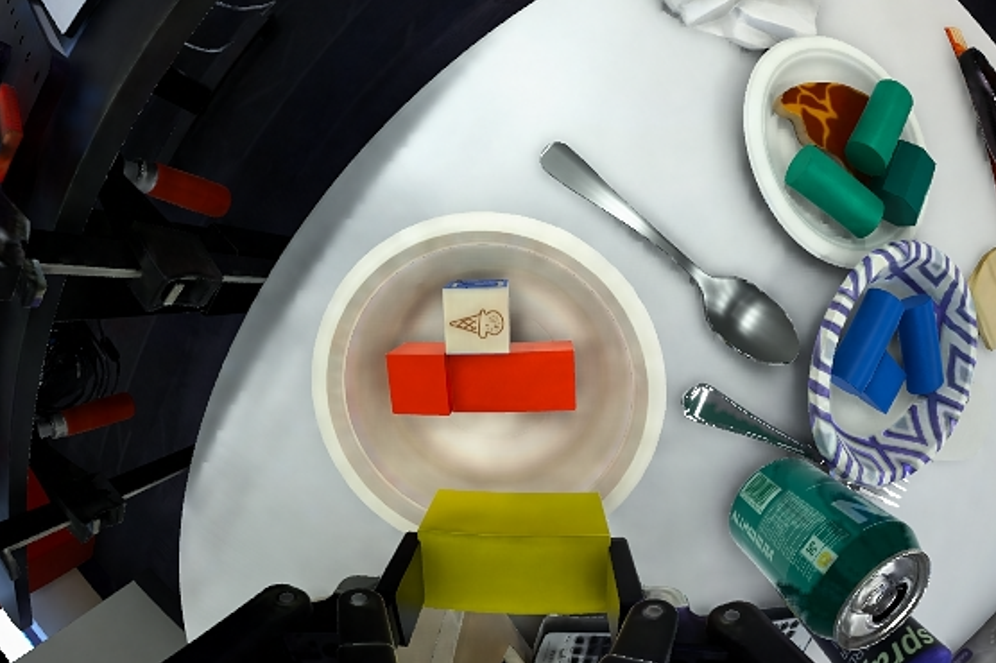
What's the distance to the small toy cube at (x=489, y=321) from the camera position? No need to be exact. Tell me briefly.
It's about 0.20 meters away.
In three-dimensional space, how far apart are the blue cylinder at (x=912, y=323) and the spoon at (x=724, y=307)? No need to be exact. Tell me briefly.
Straight line: 0.13 meters.
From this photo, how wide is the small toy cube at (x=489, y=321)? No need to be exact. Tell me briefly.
My estimate is 0.03 meters.
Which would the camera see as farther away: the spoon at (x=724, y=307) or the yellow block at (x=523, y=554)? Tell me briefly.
The spoon lies farther out.
